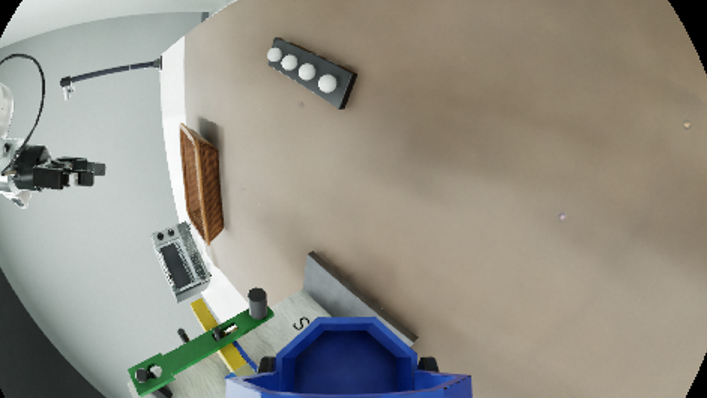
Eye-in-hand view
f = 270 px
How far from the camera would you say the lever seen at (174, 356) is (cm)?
22.8
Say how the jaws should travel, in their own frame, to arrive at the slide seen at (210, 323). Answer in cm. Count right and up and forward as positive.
-17.5, -13.5, 14.3
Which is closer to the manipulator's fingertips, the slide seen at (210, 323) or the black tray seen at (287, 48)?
slide
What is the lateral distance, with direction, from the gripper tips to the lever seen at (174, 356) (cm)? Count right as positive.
-19.4
